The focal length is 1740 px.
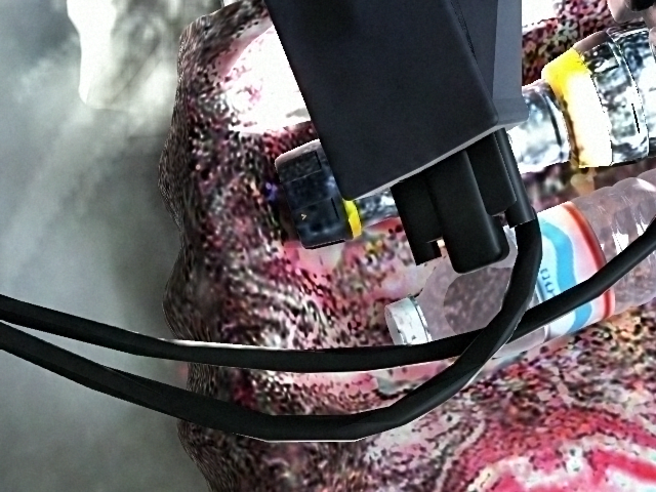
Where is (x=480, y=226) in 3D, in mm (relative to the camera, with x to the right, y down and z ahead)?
(28, -4, 322)

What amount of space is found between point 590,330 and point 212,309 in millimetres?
186

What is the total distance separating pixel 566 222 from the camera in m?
0.832

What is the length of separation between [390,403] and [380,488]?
65 mm

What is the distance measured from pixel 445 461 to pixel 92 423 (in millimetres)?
211

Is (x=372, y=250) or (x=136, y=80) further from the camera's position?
(x=136, y=80)

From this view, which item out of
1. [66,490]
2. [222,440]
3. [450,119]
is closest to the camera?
[450,119]

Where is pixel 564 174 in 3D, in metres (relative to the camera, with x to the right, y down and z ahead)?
(0.121, -0.036, 0.892)

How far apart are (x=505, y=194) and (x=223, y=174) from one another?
568 mm

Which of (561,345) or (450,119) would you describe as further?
(561,345)

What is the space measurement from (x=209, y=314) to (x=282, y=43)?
0.544 metres

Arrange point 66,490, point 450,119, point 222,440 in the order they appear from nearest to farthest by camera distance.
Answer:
point 450,119 → point 222,440 → point 66,490

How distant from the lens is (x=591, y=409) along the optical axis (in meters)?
0.812

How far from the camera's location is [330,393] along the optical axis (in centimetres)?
85.7

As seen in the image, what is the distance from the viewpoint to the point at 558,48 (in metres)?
0.882

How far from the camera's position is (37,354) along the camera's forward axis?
1.011 ft

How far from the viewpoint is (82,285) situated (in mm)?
929

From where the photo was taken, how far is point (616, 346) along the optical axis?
83.8 centimetres

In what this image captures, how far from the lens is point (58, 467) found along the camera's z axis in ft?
2.982

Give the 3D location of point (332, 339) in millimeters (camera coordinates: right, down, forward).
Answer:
(2, 47, 866)

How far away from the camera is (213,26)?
90.8 centimetres

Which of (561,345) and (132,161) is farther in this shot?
(132,161)

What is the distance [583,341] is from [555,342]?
1.4 cm
